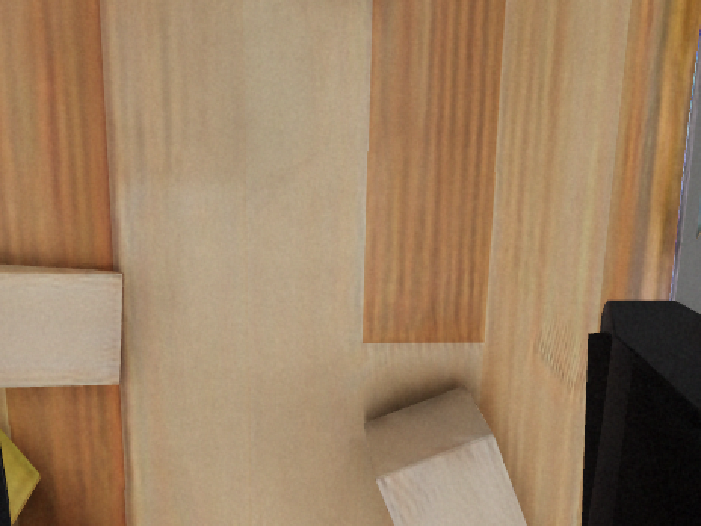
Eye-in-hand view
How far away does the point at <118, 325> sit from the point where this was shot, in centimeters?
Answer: The camera is 19 centimeters from the point at <118, 325>.
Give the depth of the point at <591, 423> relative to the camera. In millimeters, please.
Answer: The depth is 68 millimeters.
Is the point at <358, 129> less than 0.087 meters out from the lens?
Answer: No.
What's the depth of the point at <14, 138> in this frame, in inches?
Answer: Looks like 7 inches.
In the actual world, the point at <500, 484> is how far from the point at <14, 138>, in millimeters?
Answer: approx 138 millimeters
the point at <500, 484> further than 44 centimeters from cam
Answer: No.
